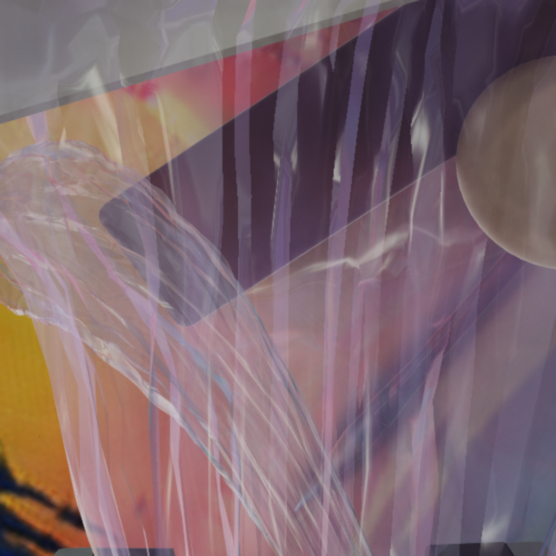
Distance of pixel (48, 413) from the lens? Answer: 9.8 in
Guess how far pixel (15, 334) is from the lens. Answer: 9.6 in
What's the depth to pixel (32, 476)? Answer: 9.9 in
Estimate depth: pixel (39, 432). Answer: 9.8 in
How far is pixel (15, 402) from me, looking through this camera? Answer: 9.8 in
More than 7 in between the camera and pixel (73, 537)? True or false? Answer: True
In this image, is pixel (45, 496) over 20 in away from the camera? True or false? Answer: False
